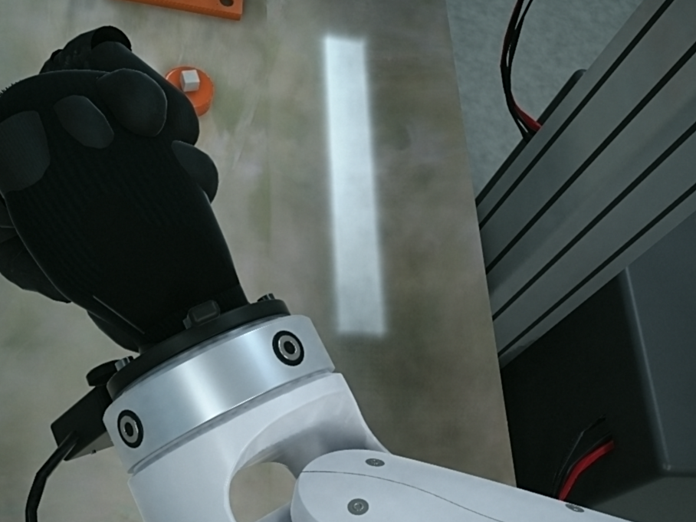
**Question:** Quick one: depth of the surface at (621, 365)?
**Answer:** 74.9 cm.

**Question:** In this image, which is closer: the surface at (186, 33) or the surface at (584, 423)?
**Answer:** The surface at (186, 33).

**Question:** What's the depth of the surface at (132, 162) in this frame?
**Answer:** 31.2 cm.

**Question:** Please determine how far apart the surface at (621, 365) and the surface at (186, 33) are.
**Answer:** 44.2 cm.

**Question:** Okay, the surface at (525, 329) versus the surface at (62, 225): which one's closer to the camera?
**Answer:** The surface at (62, 225).

